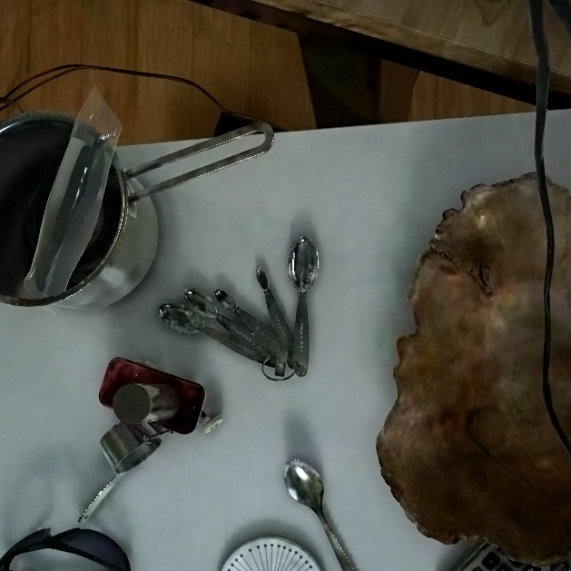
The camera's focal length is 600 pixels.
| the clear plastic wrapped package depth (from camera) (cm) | 48.1 |
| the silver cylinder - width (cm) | 3.1 |
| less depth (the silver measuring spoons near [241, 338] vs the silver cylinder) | silver cylinder |
